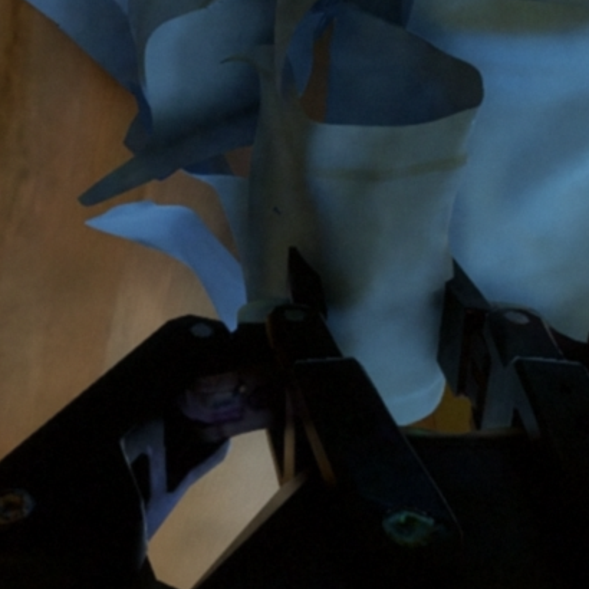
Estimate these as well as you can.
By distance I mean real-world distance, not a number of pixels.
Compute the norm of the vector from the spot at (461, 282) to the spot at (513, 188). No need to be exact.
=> about 4cm
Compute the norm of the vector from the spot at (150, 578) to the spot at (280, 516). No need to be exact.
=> about 2cm
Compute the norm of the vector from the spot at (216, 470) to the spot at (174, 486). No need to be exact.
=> about 42cm
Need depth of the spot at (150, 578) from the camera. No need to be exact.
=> about 8cm
